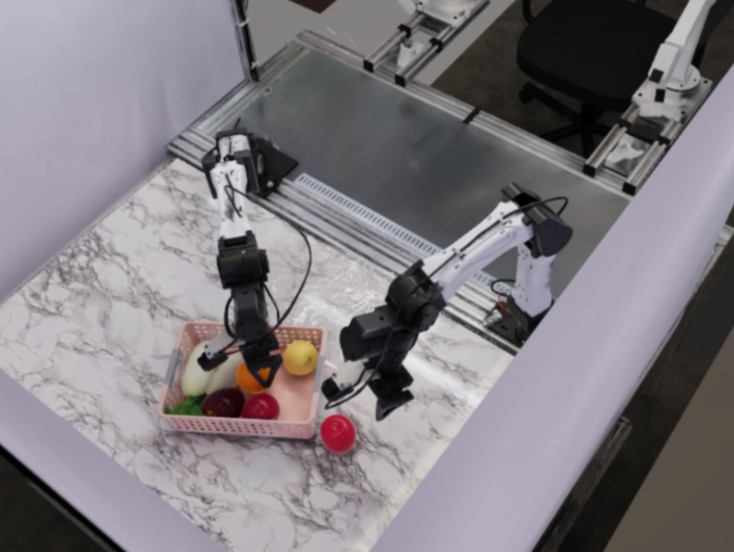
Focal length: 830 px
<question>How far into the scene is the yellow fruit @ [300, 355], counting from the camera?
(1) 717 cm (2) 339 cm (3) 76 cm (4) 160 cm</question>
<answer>(4)</answer>
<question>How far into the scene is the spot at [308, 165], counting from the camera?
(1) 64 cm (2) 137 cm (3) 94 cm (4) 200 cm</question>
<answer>(4)</answer>
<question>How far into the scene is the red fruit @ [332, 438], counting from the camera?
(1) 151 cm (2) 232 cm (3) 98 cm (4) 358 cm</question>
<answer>(1)</answer>
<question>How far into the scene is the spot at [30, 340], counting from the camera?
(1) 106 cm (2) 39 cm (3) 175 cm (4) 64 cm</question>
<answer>(3)</answer>
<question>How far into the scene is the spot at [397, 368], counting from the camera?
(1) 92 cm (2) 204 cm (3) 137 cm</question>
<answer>(3)</answer>
